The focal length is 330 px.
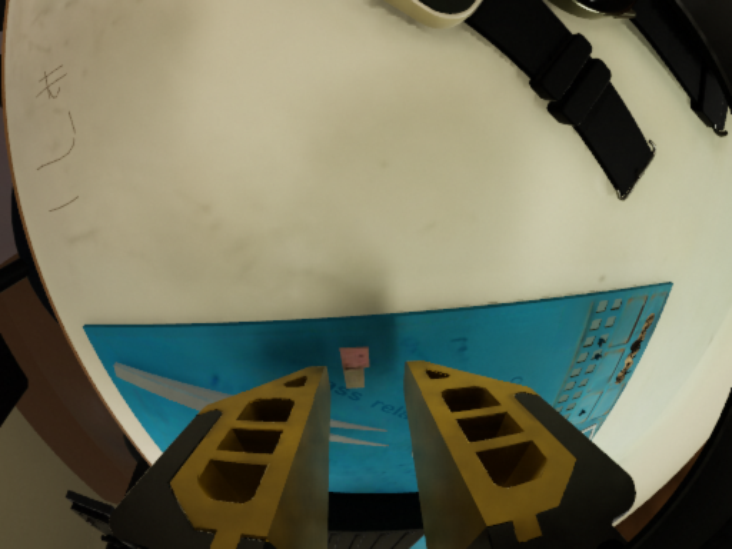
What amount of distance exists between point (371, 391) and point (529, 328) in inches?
2.36

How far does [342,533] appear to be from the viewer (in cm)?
13.0

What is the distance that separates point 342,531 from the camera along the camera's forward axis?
12.8 centimetres

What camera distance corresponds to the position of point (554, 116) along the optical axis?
0.072 m

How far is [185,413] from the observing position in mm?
114

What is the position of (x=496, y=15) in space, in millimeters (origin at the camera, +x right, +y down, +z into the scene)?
(31, -62, 56)

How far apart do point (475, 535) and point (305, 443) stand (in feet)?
0.119

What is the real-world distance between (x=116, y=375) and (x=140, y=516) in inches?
3.79

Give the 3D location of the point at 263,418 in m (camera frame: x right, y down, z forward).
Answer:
(-0.025, 0.035, 0.073)

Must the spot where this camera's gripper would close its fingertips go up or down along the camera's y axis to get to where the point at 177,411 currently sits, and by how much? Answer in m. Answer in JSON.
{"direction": "down", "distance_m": 0.026}

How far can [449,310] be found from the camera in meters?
0.098

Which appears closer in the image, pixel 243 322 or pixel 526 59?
pixel 526 59

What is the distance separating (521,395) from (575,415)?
0.372 ft

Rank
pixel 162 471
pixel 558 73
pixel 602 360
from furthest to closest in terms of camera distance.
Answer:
pixel 602 360, pixel 558 73, pixel 162 471

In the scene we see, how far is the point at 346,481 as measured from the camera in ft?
0.470

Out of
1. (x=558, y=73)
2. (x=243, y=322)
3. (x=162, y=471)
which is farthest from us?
(x=243, y=322)

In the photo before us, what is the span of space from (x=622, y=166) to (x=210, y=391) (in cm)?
16.0

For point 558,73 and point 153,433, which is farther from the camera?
point 153,433

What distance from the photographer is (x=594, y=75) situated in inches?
2.38

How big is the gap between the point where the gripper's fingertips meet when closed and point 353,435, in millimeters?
46

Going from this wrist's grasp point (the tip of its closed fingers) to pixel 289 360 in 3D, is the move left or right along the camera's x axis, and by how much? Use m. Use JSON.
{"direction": "left", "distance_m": 0.025}

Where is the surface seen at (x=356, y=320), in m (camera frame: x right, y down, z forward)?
(-0.003, 0.014, 0.096)

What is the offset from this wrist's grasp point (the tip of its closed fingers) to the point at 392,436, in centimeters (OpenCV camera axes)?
(1.1, 3.7, 3.1)

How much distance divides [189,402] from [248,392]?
0.051 meters

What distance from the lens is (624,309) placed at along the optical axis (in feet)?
0.343

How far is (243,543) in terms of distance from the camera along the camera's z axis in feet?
0.097
